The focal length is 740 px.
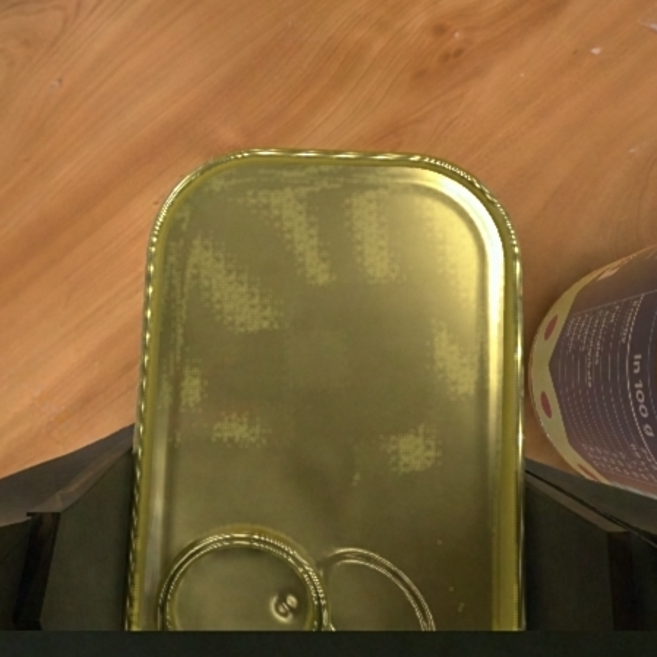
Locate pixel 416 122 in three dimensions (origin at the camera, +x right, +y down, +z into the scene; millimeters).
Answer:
(33, -78, 282)

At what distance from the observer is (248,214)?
110mm

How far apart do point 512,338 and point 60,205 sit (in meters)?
0.22

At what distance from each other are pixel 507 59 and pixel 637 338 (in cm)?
14.7

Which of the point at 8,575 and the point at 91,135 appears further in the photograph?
the point at 91,135

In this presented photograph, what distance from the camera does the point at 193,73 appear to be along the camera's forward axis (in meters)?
0.28

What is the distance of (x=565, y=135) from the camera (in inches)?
11.11

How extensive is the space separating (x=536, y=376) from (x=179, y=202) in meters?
0.18

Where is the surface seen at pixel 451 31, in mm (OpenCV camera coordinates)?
(46, -113, 285)

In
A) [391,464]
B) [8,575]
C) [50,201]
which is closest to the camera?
[8,575]

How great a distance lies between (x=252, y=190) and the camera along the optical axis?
11.0 cm

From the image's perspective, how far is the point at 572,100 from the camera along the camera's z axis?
0.929ft

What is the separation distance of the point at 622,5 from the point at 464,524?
250 mm

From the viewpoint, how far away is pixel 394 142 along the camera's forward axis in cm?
28.2

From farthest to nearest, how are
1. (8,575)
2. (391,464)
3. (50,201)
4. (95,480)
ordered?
1. (50,201)
2. (391,464)
3. (95,480)
4. (8,575)

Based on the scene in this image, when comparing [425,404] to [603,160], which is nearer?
[425,404]

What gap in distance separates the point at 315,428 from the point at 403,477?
0.01 m

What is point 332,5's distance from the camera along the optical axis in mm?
286

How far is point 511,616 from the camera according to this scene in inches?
4.03

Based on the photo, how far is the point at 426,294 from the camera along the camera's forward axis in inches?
4.32

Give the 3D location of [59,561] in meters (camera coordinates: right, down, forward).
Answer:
(-0.026, 0.022, 0.070)

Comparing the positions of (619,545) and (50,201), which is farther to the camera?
(50,201)

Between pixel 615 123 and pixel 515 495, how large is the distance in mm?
220
